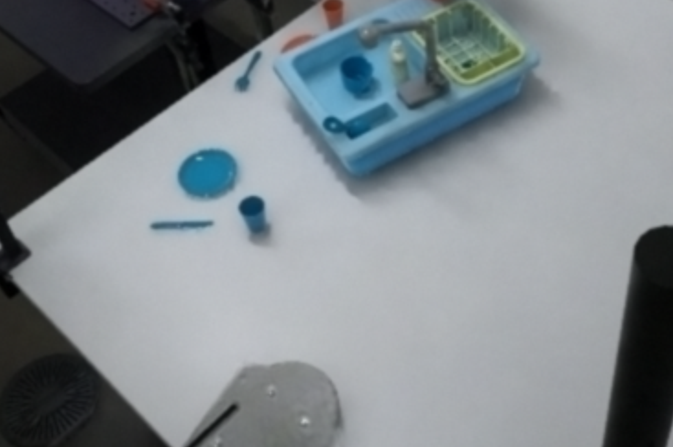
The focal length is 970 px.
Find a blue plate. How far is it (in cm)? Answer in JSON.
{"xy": [222, 167], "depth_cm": 164.1}
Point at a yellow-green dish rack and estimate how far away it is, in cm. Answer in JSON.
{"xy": [496, 65], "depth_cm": 165.8}
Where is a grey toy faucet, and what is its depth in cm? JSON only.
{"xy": [424, 90], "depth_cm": 158.6}
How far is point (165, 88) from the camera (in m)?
2.429
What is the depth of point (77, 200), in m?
1.614
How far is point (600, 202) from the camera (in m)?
1.556
